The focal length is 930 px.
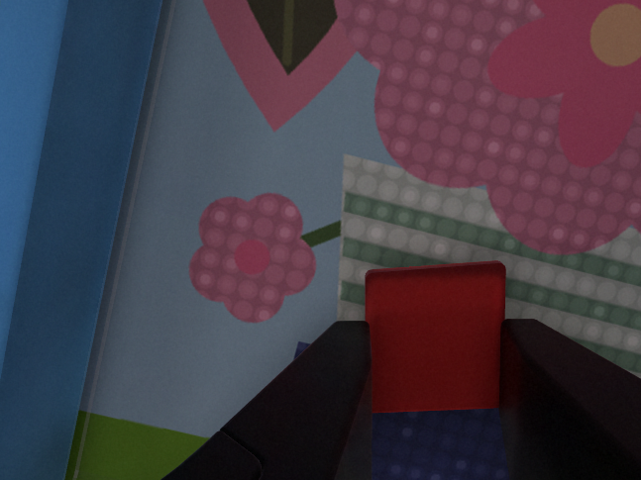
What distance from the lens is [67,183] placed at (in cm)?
10.5

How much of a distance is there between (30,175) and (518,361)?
5.6 centimetres

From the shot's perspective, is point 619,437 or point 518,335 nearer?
point 619,437

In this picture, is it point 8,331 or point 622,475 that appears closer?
point 622,475

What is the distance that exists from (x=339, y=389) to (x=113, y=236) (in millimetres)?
43

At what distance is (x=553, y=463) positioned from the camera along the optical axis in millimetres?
87

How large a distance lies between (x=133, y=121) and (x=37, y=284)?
22mm

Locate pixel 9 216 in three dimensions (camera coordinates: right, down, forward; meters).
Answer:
(-0.034, -0.003, 0.102)

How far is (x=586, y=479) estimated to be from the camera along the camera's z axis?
3.09 inches

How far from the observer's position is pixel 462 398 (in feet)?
0.359

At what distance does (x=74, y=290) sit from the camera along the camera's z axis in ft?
0.369

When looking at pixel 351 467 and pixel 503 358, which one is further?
pixel 503 358

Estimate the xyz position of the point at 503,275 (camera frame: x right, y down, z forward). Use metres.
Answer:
(0.021, 0.004, 0.107)

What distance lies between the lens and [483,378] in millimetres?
109

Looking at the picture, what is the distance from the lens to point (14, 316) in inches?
4.17

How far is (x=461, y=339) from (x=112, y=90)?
0.049 m

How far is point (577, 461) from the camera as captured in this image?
80 millimetres
